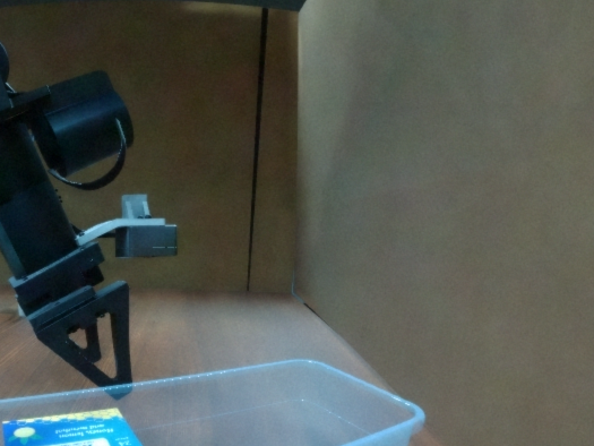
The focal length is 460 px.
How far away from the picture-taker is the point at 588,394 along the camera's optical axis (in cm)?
24.2

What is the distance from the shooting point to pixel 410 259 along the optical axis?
0.54 meters

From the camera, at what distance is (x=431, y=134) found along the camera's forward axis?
0.48 metres

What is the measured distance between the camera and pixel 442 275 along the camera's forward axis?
45.7cm

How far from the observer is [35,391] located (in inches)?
17.41

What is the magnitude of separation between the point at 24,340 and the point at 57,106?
483 mm

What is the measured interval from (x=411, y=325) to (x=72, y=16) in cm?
106.7

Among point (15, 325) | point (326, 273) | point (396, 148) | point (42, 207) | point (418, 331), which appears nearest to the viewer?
point (42, 207)

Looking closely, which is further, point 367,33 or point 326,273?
point 326,273

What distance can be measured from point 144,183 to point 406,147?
741mm

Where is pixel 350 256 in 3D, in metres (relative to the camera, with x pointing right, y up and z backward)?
(0.089, -0.055, -0.766)

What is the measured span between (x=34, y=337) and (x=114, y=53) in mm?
733

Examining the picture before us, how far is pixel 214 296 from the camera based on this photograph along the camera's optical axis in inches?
42.67

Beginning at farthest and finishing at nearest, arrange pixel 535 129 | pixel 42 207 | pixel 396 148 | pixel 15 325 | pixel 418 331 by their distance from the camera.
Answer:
pixel 15 325 → pixel 396 148 → pixel 418 331 → pixel 535 129 → pixel 42 207

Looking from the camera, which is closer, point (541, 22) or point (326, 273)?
point (541, 22)

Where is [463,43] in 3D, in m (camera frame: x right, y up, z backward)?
(0.161, 0.177, -0.409)

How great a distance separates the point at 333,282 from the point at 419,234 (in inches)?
14.51

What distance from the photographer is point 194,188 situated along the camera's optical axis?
3.677 ft

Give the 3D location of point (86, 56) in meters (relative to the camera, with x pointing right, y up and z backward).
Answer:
(-0.507, 0.436, -1.025)

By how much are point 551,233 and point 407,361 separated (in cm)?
28.5

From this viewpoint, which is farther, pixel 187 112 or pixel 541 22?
pixel 187 112

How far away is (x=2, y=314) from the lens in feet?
2.45

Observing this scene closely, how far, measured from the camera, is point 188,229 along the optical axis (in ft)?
3.70
